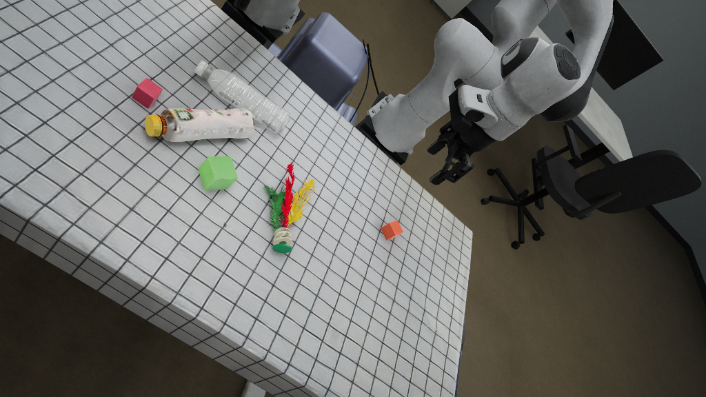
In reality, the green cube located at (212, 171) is 6.9 cm wide.
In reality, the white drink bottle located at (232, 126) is 5.7 cm wide.
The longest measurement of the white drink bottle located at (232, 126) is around 19.1 cm.
